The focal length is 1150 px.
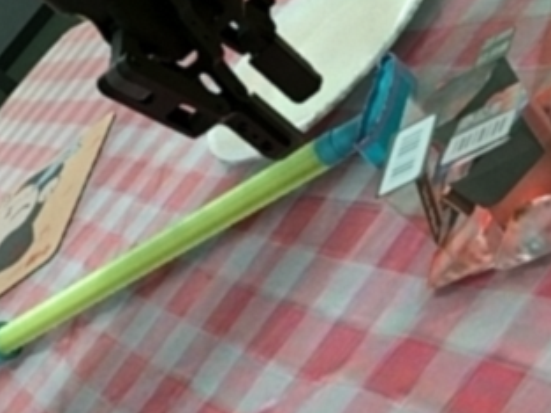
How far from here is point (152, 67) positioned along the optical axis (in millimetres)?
541

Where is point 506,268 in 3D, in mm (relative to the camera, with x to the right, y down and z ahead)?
(92, 25, 453)

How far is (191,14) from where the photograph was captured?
568 millimetres

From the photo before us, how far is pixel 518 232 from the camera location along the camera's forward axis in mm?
443

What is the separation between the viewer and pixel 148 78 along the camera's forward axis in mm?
536

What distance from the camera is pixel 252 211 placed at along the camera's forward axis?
679 mm

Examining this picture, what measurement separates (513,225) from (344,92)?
236 millimetres

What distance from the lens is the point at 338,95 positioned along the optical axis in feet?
2.178

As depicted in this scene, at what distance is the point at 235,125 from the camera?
0.585 m

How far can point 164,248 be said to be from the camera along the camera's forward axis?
2.347 feet

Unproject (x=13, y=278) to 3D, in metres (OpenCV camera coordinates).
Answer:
(-0.214, 0.060, 0.969)

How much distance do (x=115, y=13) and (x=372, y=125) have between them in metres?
0.145

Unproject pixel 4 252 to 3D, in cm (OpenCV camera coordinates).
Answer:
(-23.7, 4.1, 104.3)

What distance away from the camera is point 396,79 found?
616 mm
